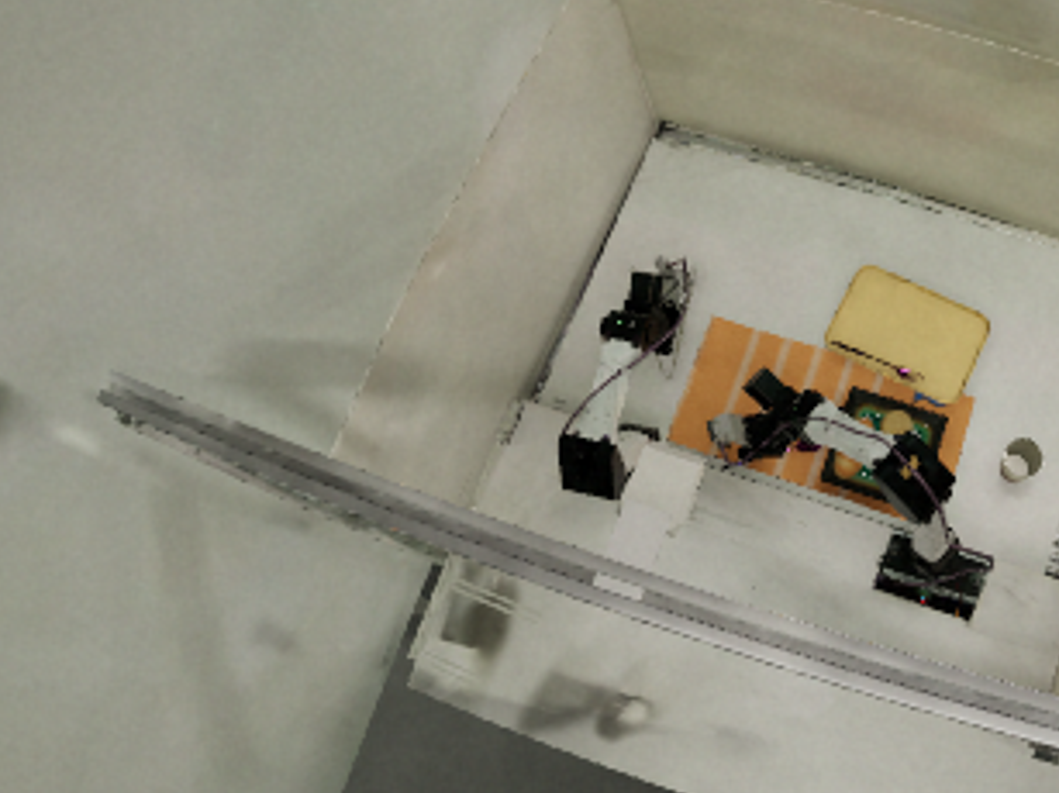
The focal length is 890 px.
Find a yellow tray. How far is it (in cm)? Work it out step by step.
Pixel: (922, 318)
Edges: (841, 302), (975, 364)
Size in the image = √((975 - 841)² + (364 - 302)²) = 148 px
Actual size ≈ 31.0 cm
Depth = focal length · actual size / size in the image = 890 · 31.0 / 148 = 186.4 cm
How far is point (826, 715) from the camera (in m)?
1.58
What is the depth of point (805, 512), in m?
1.72
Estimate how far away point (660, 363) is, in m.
1.86
